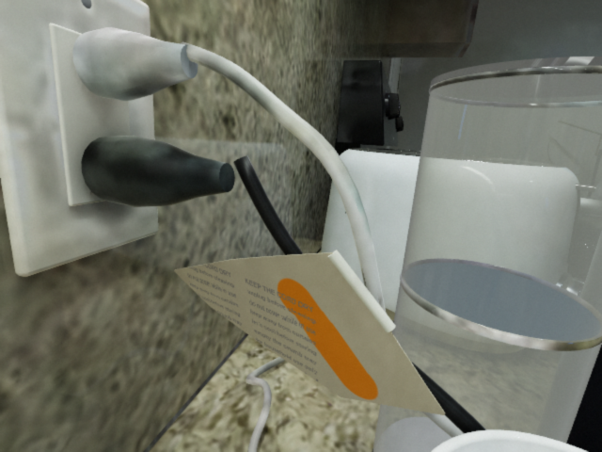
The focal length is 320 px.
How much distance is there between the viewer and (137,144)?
0.426ft

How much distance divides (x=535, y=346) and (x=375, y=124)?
0.52 metres

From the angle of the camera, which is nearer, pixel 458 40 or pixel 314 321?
pixel 314 321

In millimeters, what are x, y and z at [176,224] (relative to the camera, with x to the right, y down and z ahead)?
(-81, -1, 208)

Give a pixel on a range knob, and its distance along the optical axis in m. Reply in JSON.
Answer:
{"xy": [392, 105], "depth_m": 0.630}

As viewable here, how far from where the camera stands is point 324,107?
0.51 m

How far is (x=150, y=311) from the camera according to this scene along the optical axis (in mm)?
196

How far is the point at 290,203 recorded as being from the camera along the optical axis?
1.372 feet

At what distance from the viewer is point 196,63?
124 mm

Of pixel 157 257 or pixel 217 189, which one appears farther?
pixel 157 257

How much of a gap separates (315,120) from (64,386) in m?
0.42

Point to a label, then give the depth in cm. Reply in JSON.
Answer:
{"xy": [259, 294], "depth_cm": 15.4}

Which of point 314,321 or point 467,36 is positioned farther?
point 467,36

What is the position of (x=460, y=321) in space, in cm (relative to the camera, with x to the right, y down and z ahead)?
(6.2, 3.7, 12.6)

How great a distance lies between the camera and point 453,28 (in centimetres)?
118.0

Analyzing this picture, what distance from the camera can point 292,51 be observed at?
352 mm

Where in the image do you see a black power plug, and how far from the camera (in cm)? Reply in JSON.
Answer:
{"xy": [174, 173], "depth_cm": 12.5}

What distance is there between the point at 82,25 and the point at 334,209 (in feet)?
1.12

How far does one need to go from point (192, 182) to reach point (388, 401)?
0.12 metres

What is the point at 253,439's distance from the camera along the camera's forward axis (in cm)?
20.9
